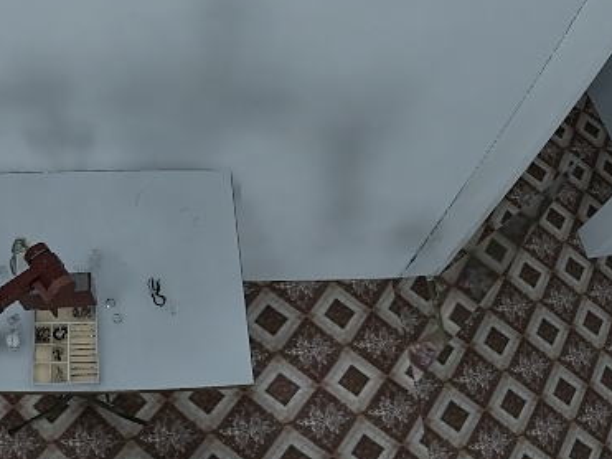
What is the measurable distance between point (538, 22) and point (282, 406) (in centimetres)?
151.5

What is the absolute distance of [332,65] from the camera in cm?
134.4

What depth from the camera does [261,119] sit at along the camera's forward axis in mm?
1485

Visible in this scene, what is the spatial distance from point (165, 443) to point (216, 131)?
111.6 centimetres

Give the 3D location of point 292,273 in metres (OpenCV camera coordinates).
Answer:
(-0.050, 0.167, 2.306)

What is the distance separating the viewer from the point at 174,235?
4.971 feet

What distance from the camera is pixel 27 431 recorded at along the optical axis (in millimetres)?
1856

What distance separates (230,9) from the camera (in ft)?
3.80

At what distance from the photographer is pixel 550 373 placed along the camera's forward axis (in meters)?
2.38

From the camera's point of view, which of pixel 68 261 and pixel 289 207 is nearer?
pixel 68 261

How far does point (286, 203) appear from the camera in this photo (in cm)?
185.4

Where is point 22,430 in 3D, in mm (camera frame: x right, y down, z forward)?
(-927, 691, 1790)

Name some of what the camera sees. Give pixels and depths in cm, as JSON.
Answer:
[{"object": "jewelry tray", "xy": [43, 377], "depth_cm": 126.0}]

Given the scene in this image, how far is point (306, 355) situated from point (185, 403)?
1.571ft

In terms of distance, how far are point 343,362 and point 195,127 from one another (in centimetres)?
115.2

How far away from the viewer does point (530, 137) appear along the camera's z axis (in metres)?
1.71

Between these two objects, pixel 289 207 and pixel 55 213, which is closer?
pixel 55 213

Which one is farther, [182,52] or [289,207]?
[289,207]
